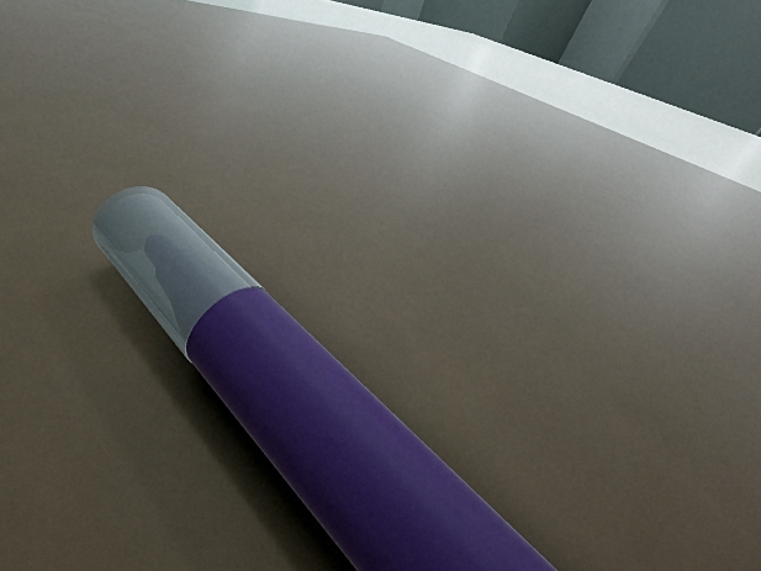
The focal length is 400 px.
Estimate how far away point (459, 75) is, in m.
0.42
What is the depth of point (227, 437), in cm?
6.0
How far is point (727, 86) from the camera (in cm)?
124.3
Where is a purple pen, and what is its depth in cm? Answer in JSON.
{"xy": [381, 493], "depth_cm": 4.3}
